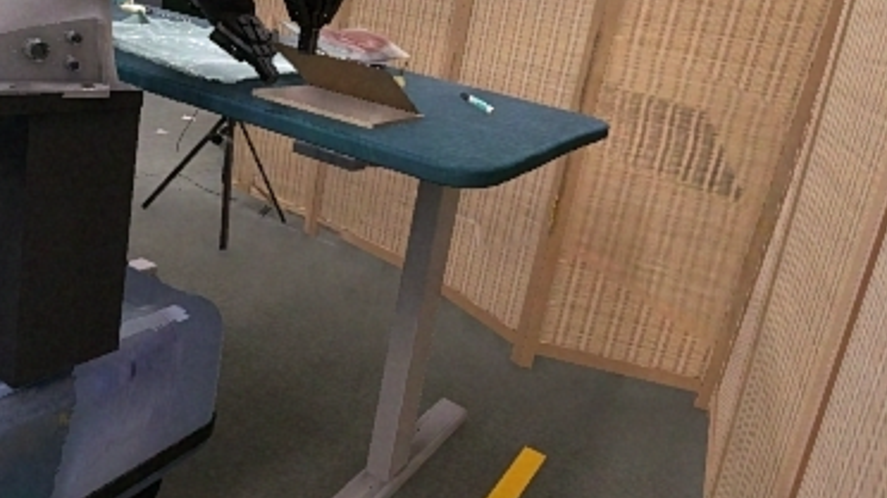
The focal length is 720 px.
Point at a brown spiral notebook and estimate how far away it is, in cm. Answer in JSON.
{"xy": [327, 89], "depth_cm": 117.8}
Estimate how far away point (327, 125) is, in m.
0.966
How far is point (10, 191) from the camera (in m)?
0.815
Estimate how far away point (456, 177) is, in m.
0.880
